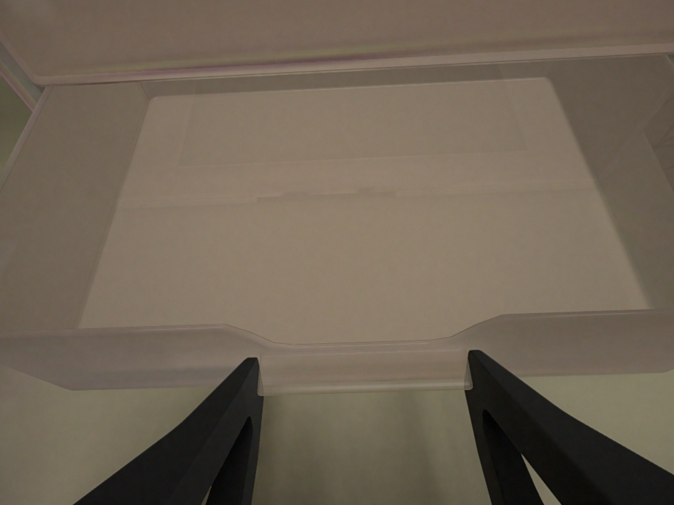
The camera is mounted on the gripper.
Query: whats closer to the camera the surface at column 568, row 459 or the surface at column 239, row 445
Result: the surface at column 568, row 459
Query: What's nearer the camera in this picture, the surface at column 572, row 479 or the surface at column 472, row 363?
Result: the surface at column 572, row 479
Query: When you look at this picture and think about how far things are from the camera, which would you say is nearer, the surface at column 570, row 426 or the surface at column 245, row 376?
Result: the surface at column 570, row 426
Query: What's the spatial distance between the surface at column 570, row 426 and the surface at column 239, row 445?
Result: 71 millimeters
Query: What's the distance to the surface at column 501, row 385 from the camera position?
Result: 88 millimeters
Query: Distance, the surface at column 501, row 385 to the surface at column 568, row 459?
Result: 24 millimeters
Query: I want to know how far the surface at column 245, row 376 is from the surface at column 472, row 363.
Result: 57 millimeters
